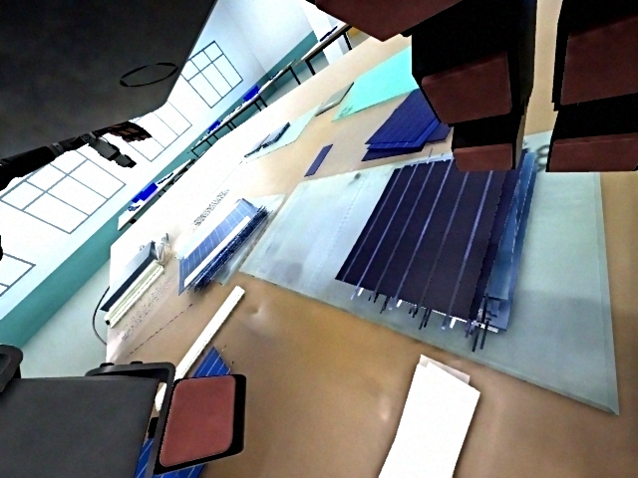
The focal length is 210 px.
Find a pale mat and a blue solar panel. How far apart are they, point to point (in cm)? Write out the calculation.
Pale mat: pixel (270, 204), depth ≈ 48.6 cm
Blue solar panel: pixel (237, 219), depth ≈ 45.7 cm
Offset in the image plane ≈ 7.5 cm
Depth offset = 48.6 - 45.7 = 2.9 cm
Total distance = sqrt(offset in the image plane^2 + depth offset^2) = sqrt(7.5^2 + 2.9^2) = 8.0 cm
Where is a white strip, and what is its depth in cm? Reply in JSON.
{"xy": [448, 414], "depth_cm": 12.8}
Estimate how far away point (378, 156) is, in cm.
35.4
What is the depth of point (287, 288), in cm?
28.2
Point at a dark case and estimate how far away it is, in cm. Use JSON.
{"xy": [149, 254], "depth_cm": 74.7}
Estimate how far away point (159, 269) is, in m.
0.654
